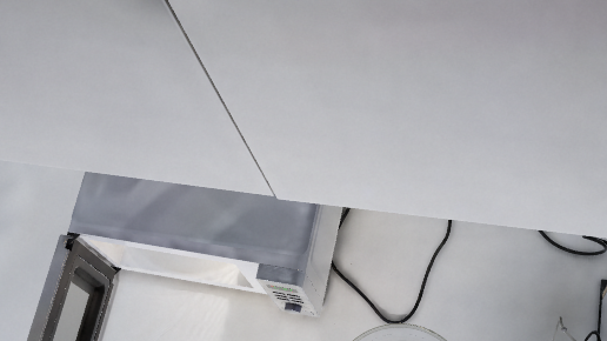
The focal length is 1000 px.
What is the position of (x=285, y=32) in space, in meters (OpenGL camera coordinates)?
(-0.016, 0.120, -0.872)

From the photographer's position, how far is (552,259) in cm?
188.8

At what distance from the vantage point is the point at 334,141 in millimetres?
1097

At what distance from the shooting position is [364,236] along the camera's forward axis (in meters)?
1.961

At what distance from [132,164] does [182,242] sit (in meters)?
0.447

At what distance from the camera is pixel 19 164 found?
84.19 inches

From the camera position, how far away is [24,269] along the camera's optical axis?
6.723 feet

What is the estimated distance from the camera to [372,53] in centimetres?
88.0

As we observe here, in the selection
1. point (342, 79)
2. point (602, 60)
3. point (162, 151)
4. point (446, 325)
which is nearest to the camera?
point (602, 60)

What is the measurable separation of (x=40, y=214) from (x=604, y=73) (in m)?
1.493

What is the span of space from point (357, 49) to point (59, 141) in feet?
1.801

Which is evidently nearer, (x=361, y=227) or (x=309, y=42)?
(x=309, y=42)

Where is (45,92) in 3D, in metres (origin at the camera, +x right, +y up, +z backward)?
(-0.289, 0.088, -1.130)

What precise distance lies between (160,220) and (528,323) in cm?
70.0

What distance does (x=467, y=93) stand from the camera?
0.921 m

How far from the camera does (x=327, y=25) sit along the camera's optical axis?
84.5cm

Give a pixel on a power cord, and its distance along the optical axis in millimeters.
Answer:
[588, 238], 1787 millimeters

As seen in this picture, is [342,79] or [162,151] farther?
[162,151]
